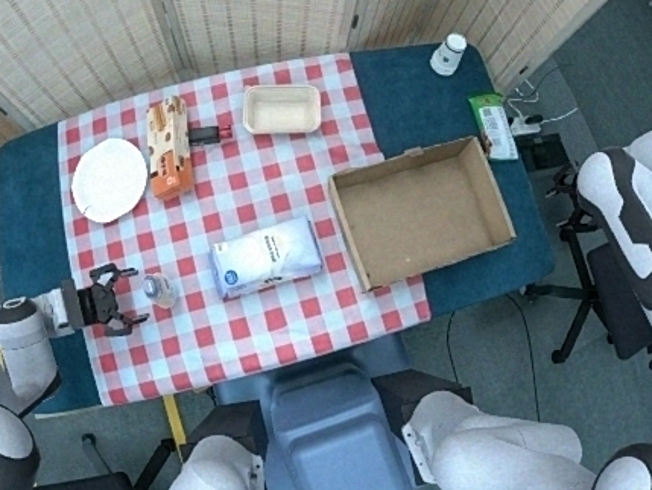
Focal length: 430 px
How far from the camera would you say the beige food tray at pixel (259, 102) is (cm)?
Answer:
approximately 101.1 centimeters
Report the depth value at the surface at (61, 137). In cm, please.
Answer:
approximately 95.5 centimeters
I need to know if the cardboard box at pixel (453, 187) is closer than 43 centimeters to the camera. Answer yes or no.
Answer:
no
